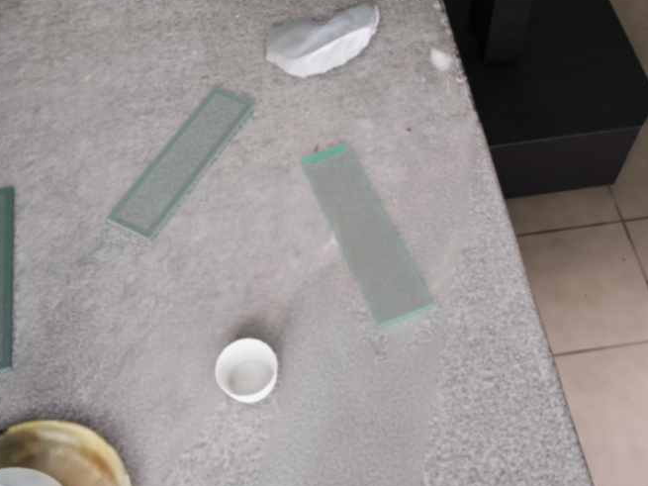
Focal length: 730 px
### depth from camera for the glass strip at <385, 285>
In meters, please.
0.774 m.

### From the camera, how far is the small glass strip at <158, 188>? In meters, please.
0.849 m.

### Please work out how wide the white tea cup at <247, 364> is. In meters, please.
0.060 m.

